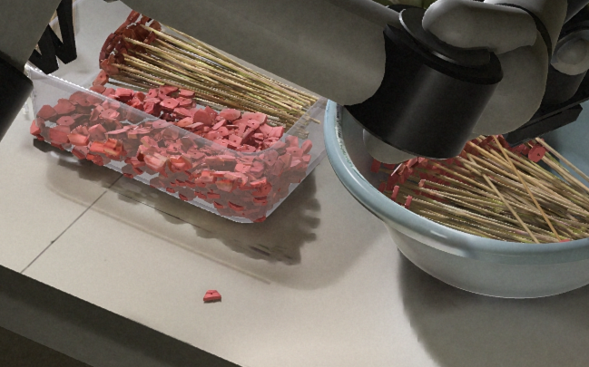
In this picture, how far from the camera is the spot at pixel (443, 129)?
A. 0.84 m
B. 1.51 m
B. 1.51 m
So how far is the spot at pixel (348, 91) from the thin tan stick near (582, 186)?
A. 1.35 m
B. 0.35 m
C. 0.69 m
C. 0.69 m
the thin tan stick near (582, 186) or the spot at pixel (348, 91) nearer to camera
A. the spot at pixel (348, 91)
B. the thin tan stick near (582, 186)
A. the spot at pixel (348, 91)
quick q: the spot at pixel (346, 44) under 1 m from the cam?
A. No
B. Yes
A. No
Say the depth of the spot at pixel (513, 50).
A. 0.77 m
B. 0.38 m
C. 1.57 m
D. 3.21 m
C. 1.57 m
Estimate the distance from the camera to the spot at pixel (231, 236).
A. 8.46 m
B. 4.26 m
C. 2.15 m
C. 2.15 m
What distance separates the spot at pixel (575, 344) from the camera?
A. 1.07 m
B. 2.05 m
B. 2.05 m
